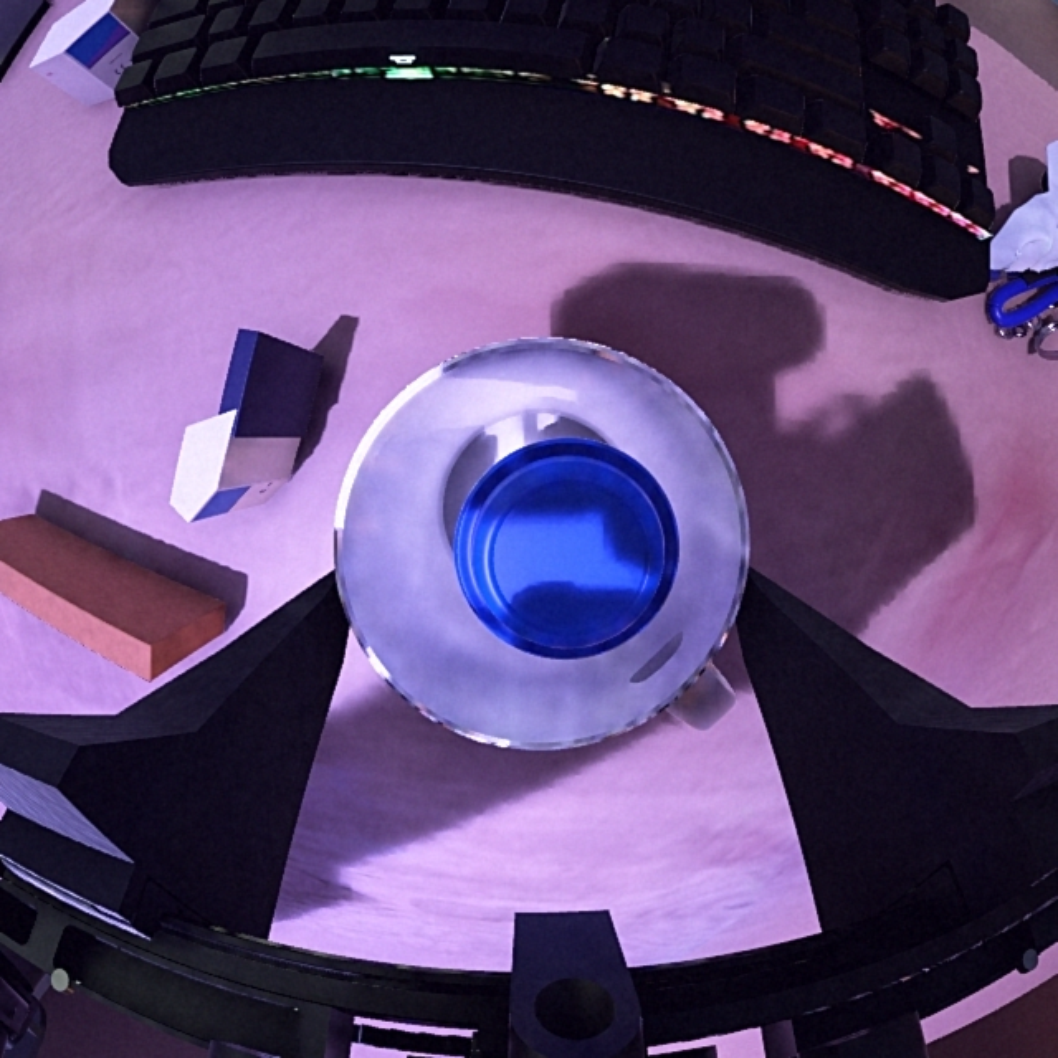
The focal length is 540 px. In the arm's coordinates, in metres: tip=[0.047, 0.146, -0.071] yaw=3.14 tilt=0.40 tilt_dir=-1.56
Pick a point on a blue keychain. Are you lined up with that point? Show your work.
Blue keychain: pixel (1022, 314)
Where the gripper would land: (543, 577)
Error right in the image ≈ 0.207 m
Error up in the image ≈ 0.098 m
Image right, in the arm's axes = (cos(yaw), sin(yaw)) = (cos(3.14), sin(3.14)) = (-1.000, 0.002)
Image up, in the arm's axes = (-sin(yaw), cos(yaw)) = (-0.002, -1.000)
Move = error right × image right + error up × image up = 0.207 × (-1.000, 0.002) + 0.098 × (-0.002, -1.000) = (-0.207, -0.098) m
Target = tip + move = (0.047, 0.146) + (-0.207, -0.098) = (-0.160, 0.048) m
Distance to move = √((-0.207)² + (-0.098)²) = 0.229 m
Lined up (within 0.02 m)? 0.229 ≥ 0.02, so no
